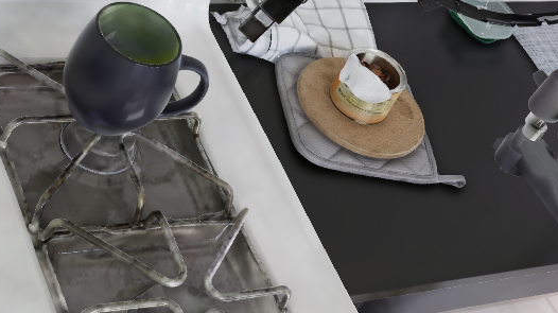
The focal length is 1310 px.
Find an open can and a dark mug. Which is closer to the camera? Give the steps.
Open can: pixel (351, 86), depth: about 167.2 cm
Dark mug: pixel (131, 76), depth: about 120.3 cm
Comparison: 120.3 < 167.2
Closer to the camera: dark mug
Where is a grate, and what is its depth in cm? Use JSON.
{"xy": [157, 277], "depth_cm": 116.3}
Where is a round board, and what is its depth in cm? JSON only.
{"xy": [398, 128], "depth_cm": 174.2}
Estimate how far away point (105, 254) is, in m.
1.24
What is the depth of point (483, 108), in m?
1.89
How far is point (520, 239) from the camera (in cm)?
170.2
